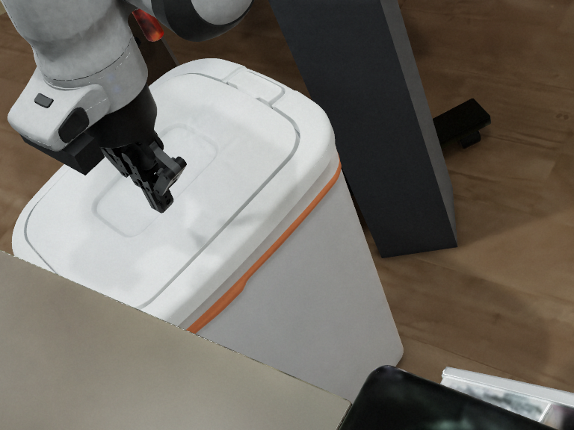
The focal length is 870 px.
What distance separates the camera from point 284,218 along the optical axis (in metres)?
1.023

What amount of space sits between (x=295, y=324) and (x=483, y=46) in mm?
943

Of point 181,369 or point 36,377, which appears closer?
point 181,369

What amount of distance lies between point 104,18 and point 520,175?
3.508 ft

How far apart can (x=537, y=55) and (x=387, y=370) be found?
58.21 inches

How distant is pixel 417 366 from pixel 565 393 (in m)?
1.001

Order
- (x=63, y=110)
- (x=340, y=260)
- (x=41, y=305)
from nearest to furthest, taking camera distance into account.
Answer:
(x=41, y=305) < (x=63, y=110) < (x=340, y=260)

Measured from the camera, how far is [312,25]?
1167 mm

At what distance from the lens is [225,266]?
97.3cm

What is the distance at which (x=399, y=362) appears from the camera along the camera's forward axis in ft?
4.806

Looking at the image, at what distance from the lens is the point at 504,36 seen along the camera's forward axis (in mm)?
1838

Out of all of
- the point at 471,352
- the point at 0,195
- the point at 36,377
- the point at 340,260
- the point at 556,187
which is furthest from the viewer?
the point at 0,195

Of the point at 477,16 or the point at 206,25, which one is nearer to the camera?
the point at 206,25

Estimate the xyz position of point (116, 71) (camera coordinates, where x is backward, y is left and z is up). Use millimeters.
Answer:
(-753, 147, 125)

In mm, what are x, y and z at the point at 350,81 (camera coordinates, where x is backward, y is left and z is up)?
(-1247, -92, 192)

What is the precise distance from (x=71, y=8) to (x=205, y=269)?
360 mm

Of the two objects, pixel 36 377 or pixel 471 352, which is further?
pixel 471 352

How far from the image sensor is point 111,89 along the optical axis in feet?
2.492

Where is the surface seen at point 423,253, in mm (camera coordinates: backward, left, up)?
(-1579, -248, -70)

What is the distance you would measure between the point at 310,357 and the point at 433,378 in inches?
11.77

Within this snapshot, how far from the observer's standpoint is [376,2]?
3.712 ft

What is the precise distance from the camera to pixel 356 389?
1373 millimetres

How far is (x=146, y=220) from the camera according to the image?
103.0 cm
